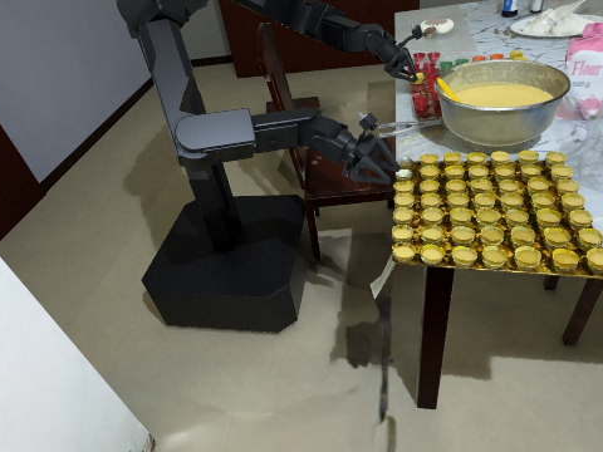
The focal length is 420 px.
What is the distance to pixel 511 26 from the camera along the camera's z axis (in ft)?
5.156

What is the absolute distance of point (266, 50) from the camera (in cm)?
141.6

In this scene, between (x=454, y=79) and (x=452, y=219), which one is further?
(x=454, y=79)

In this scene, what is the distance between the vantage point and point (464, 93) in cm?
108.6

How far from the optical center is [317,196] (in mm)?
1663

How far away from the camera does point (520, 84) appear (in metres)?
1.068

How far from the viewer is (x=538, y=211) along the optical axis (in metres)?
0.808

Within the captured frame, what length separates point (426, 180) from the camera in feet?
3.141

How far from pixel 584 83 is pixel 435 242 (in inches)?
23.06

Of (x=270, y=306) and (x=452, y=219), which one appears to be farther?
(x=270, y=306)

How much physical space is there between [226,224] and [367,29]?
0.842 metres

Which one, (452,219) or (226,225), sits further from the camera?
(226,225)

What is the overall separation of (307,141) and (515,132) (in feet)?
1.477

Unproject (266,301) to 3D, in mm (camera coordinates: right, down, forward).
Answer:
(-125, 272, 1492)

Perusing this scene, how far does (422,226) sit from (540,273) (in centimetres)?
22.0

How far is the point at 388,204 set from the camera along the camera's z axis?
211.0cm

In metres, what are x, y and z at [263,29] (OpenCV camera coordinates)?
(-0.132, -0.671, 1.425)
